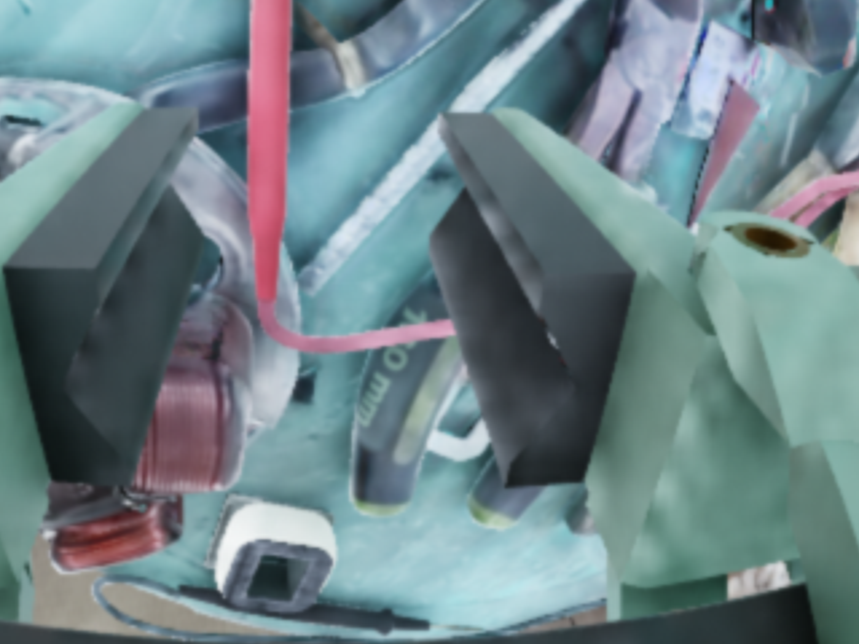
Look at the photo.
Query: distance from fingertips to the black probe seen at (366,621), in meters?
Result: around 0.181 metres
Query: What's the along-axis gap between the gripper tips and the point at (385,245), in meters?
Result: around 0.061 metres
Query: The point at (385,245) sits on which side of the fingers, left or right?
Result: right
Query: the depth at the point at (830,224), in meters?
Result: around 0.191 metres
